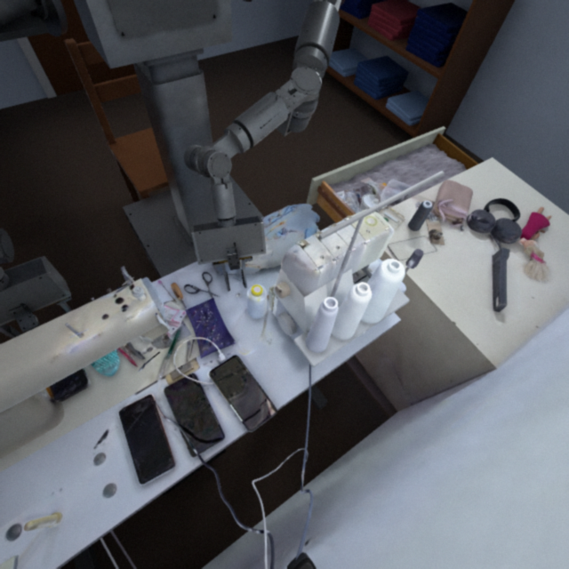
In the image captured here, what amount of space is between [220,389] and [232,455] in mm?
771

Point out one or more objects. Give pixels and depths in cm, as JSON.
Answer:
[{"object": "phone", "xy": [154, 448], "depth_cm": 68.6}, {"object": "off-white sewing machine", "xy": [23, 358], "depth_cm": 55.9}, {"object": "doll", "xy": [532, 268], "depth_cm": 112.1}, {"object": "white thread cone", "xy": [350, 308], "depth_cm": 60.8}, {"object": "chair", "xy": [129, 152], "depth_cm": 159.5}]

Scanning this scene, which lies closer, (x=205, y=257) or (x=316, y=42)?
(x=205, y=257)

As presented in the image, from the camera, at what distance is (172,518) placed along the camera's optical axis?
4.067ft

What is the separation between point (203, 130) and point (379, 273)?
0.755 m

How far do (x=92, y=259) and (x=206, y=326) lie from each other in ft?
4.386

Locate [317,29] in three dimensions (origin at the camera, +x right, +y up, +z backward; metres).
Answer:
(0.085, 0.649, -0.851)

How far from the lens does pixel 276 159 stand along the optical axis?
7.680ft

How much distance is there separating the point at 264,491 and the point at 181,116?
1.354m

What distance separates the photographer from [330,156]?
240.1 centimetres

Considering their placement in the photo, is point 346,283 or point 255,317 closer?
point 346,283

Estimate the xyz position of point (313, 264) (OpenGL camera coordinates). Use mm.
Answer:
(54, 37, -625)

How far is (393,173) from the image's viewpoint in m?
1.442

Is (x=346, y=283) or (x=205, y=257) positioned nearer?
(x=346, y=283)

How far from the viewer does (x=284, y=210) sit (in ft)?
3.380

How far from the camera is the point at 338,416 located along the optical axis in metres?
1.470

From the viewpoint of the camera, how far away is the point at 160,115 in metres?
0.936

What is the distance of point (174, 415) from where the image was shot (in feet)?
2.372
